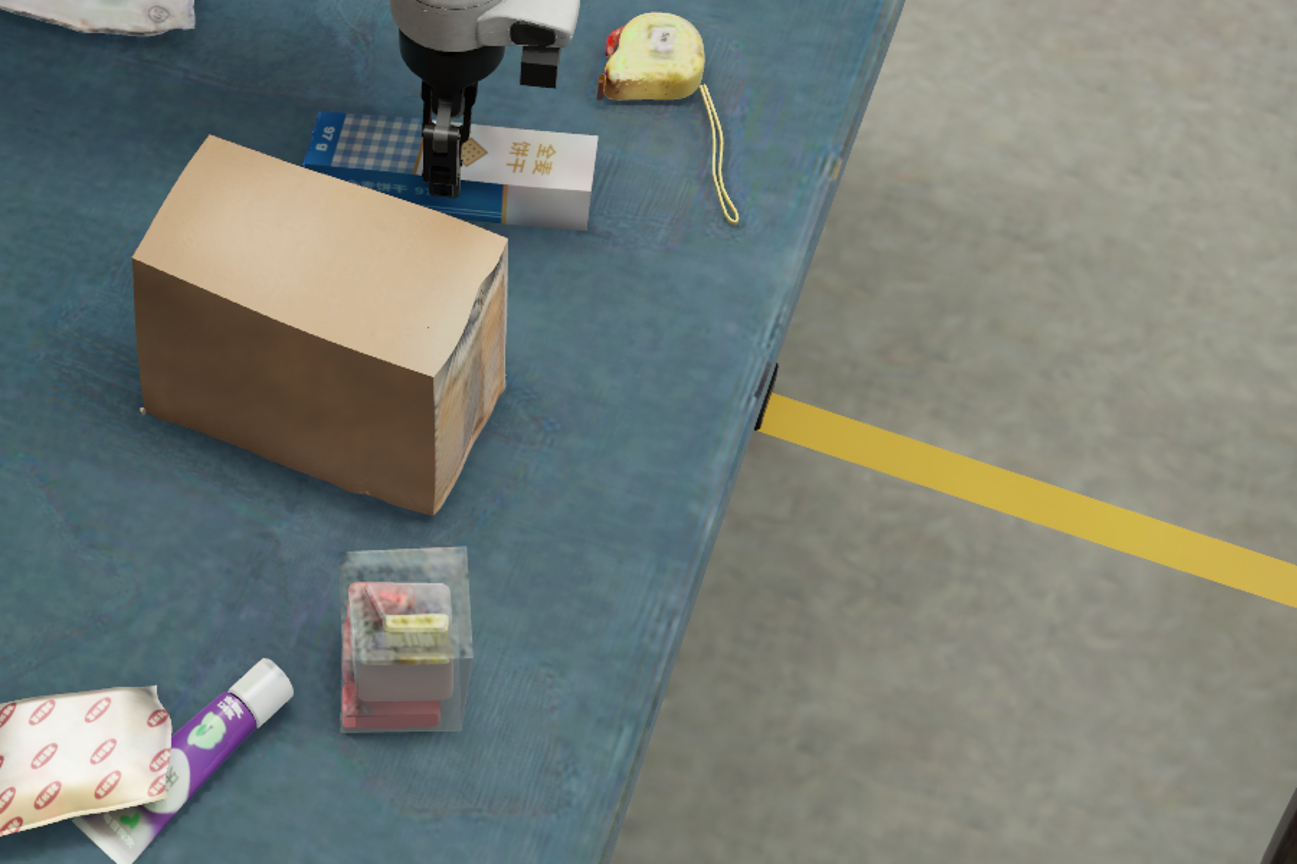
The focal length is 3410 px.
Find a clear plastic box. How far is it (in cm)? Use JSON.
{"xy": [390, 645], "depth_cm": 220.3}
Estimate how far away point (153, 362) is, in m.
2.369
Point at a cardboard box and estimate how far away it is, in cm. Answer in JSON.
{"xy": [231, 320], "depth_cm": 229.5}
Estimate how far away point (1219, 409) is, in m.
3.374
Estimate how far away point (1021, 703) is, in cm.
317.6
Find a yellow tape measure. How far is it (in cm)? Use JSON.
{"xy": [658, 65], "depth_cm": 256.9}
